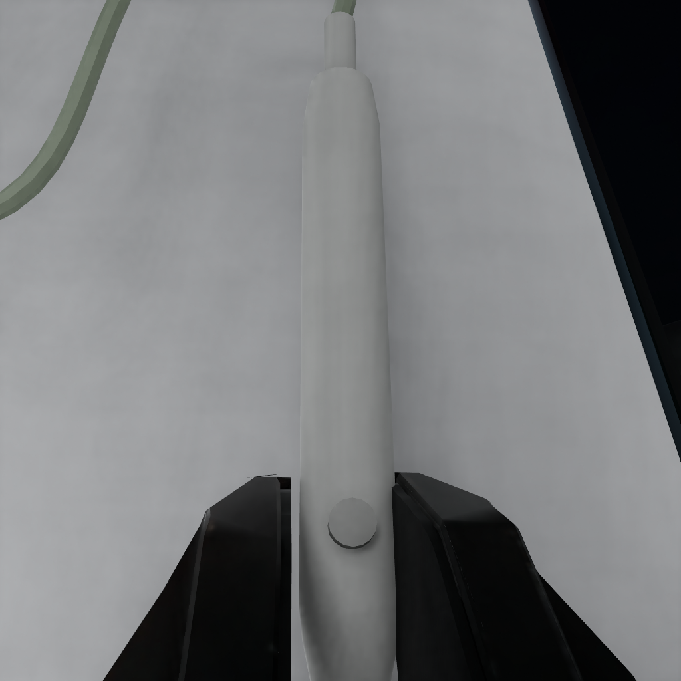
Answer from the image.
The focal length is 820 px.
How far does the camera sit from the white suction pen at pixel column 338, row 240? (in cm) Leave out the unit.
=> 11.1
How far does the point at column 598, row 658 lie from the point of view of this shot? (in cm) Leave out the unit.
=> 7.0
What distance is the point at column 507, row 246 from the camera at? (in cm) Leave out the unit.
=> 17.1
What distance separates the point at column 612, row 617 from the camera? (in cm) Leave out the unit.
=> 14.2
